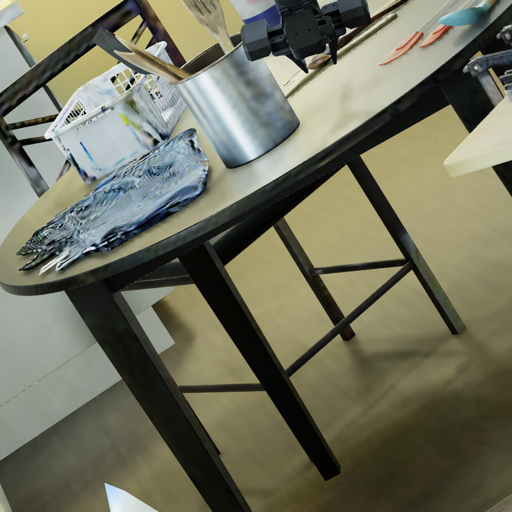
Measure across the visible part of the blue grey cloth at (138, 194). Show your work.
True size ≈ 31.1 cm
Edges: (37, 253), (206, 156)
Size in the image = √((206 - 37)² + (253 - 156)²) = 195 px
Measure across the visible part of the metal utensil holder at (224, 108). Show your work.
True size ≈ 13.2 cm
Edges: (199, 126), (273, 76)
Size in the image = √((273 - 199)² + (126 - 76)²) = 89 px
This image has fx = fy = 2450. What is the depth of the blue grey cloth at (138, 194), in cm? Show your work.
Depth = focal length × true size / size in the image = 2450 × 31.1 / 195 = 390.7 cm
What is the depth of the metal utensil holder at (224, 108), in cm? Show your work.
Depth = focal length × true size / size in the image = 2450 × 13.2 / 89 = 363.4 cm
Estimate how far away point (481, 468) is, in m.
4.188
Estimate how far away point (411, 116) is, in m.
3.620
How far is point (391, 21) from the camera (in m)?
3.944
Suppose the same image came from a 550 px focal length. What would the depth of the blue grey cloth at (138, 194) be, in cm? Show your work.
Depth = focal length × true size / size in the image = 550 × 31.1 / 195 = 87.7 cm
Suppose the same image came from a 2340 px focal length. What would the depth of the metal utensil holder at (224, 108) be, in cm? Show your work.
Depth = focal length × true size / size in the image = 2340 × 13.2 / 89 = 347.1 cm
